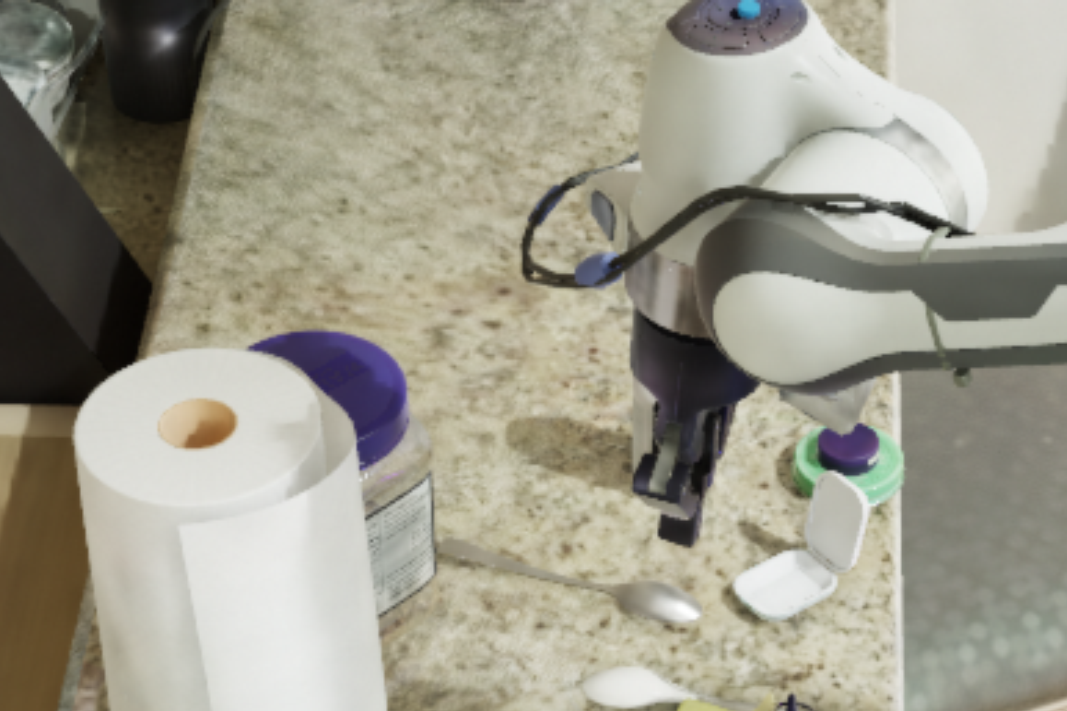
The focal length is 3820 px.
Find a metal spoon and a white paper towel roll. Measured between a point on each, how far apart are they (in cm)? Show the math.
Metal spoon: pixel (664, 598), depth ≈ 233.5 cm
White paper towel roll: pixel (200, 673), depth ≈ 207.2 cm
Difference in the image plane ≈ 26.2 cm
Depth difference = 233.5 - 207.2 = 26.3 cm
Total distance = sqrt(difference in the image plane^2 + depth difference^2) = sqrt(26.2^2 + 26.3^2) = 37.1 cm
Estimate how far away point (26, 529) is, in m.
2.546
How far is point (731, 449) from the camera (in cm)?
245.9
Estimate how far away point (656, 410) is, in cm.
205.9
